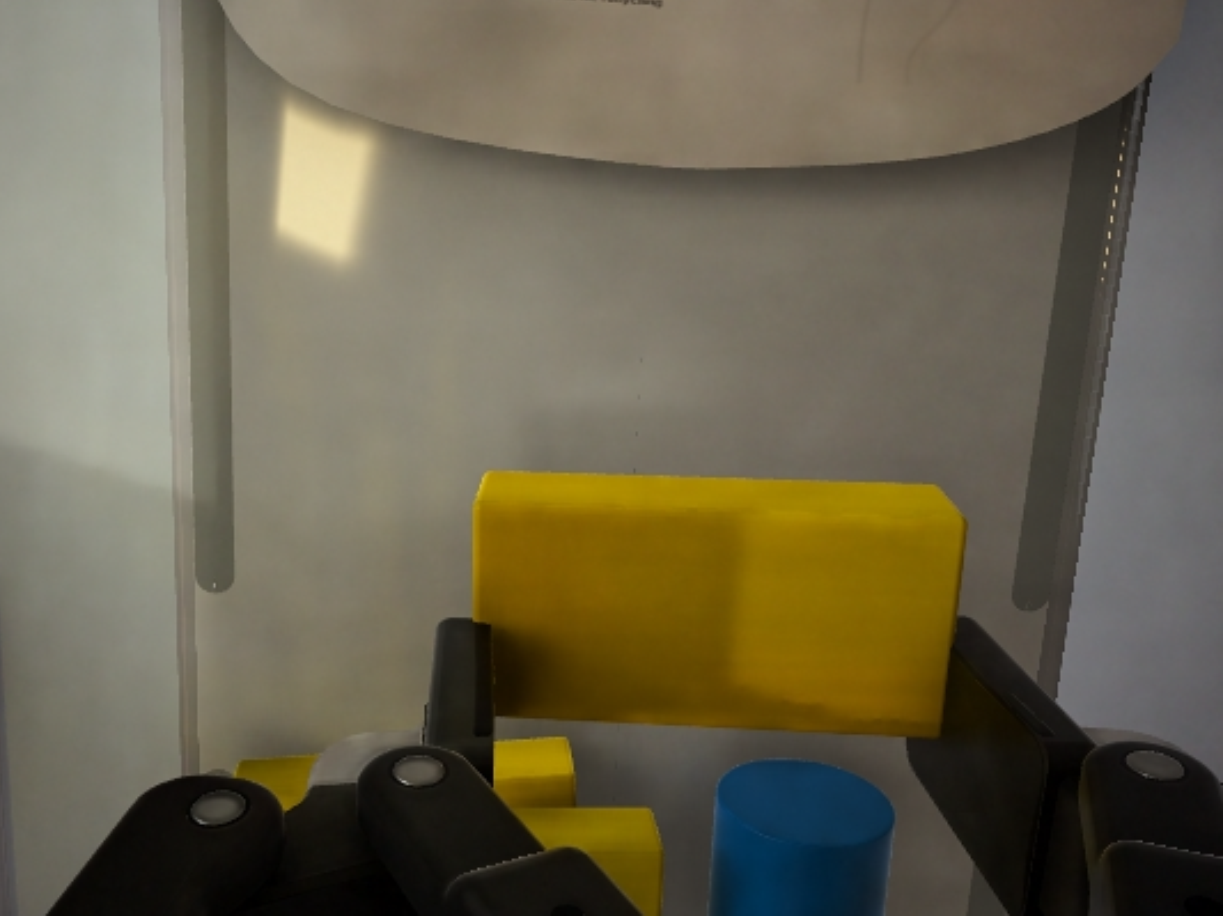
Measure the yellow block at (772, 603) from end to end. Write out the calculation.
Actual span ≈ 5.9 cm
Edge pixels: (473, 589), (957, 612)
Span in pixels = sqrt((957 - 473)^2 + (612 - 589)^2) = 485 px
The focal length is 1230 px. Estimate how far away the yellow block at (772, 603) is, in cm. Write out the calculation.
Distance = focal length * actual span / span in pixels = 1230 * 5.9 / 485 = 15.0 cm
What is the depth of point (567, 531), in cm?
15.2
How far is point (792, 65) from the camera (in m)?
0.188
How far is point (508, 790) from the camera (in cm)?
21.0
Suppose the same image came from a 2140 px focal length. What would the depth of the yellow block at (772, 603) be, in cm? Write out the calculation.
Distance = focal length * actual span / span in pixels = 2140 * 5.9 / 485 = 26.0 cm
